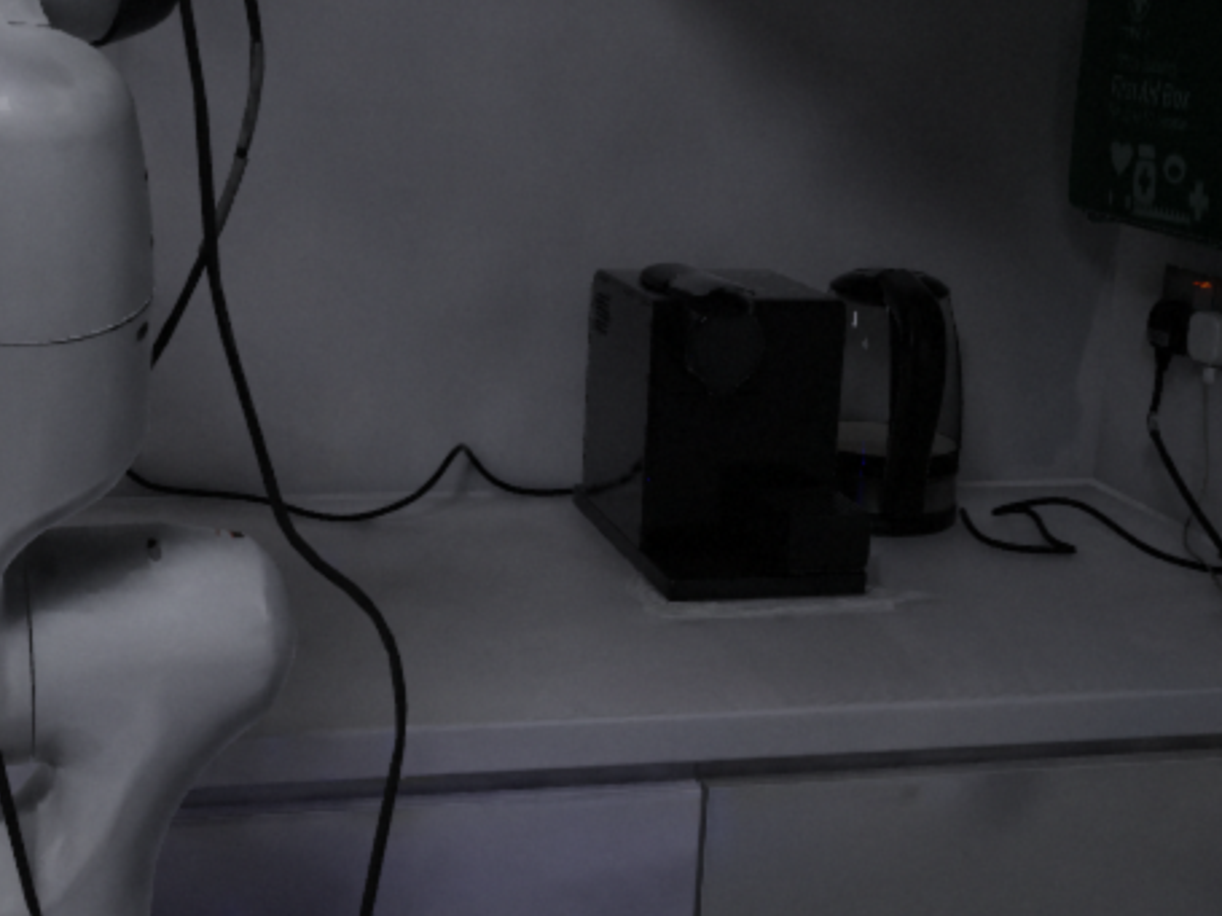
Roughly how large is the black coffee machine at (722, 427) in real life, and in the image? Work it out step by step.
True size ~ 27.3 cm
Opposite edges: (722, 269), (722, 598)
Size in the image = 598 - 269 = 329 px
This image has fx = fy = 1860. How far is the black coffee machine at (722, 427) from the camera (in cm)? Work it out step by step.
Depth = focal length * true size / size in the image = 1860 * 27.3 / 329 = 154.3 cm
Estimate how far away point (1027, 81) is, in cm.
185.9
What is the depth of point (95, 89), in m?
0.718
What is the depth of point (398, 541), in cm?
167.4
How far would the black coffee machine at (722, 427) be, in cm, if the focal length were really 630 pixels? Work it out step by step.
Depth = focal length * true size / size in the image = 630 * 27.3 / 329 = 52.3 cm
